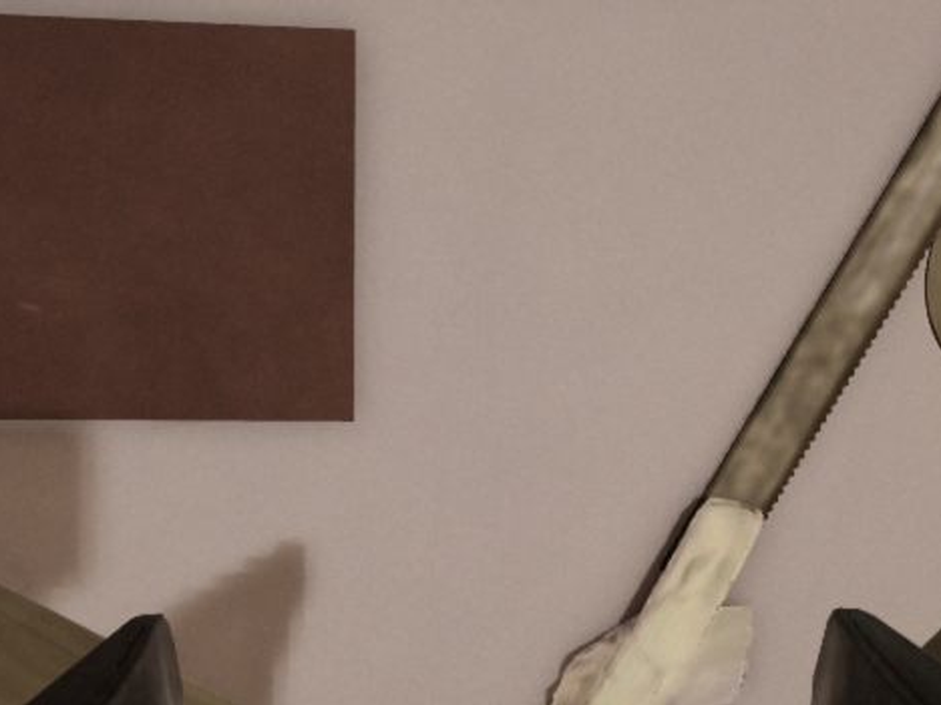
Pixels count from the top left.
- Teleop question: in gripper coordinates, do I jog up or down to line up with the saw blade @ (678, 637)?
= down
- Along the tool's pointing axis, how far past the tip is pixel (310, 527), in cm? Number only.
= 14.2
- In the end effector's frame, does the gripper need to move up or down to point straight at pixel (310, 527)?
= down
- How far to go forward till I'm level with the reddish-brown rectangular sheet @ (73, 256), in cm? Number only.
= 14.8
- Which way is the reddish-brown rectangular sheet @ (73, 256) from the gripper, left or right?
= left
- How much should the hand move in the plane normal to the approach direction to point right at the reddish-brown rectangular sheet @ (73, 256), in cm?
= left: 9.7, down: 1.6
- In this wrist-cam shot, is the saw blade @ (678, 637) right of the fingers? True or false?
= true
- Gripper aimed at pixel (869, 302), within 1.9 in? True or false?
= false
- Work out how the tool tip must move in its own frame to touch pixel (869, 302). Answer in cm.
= right: 10.7, down: 3.6, forward: 16.0
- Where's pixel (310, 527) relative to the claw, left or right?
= left
